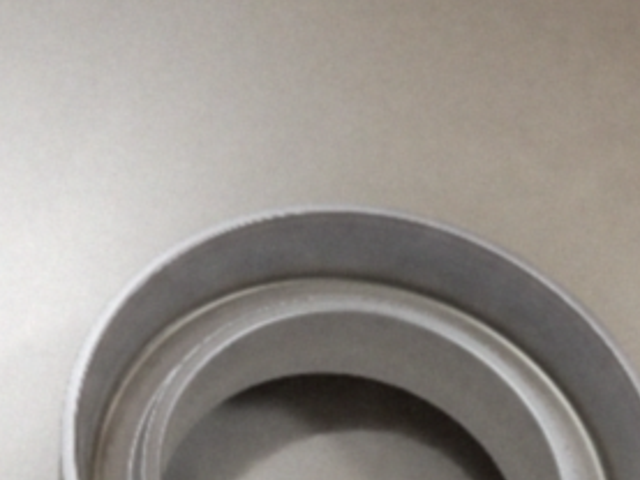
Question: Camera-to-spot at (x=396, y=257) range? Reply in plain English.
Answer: The spot at (x=396, y=257) sits 6.4 inches from the camera.

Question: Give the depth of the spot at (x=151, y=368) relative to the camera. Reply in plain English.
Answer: From the lens, the spot at (x=151, y=368) is about 6.0 inches away.

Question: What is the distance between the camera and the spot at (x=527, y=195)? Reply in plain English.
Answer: By my estimate, the spot at (x=527, y=195) is 8.4 inches from the camera.

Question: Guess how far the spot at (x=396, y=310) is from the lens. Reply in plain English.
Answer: The camera is separated from the spot at (x=396, y=310) by 6.3 inches.

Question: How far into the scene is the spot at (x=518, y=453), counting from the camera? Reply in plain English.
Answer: The spot at (x=518, y=453) has a depth from the camera of 6.2 inches.

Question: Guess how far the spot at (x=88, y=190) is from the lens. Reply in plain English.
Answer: The distance from the camera to the spot at (x=88, y=190) is 7.7 inches.

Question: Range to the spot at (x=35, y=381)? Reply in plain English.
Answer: In this image, the depth of the spot at (x=35, y=381) is roughly 6.7 inches.

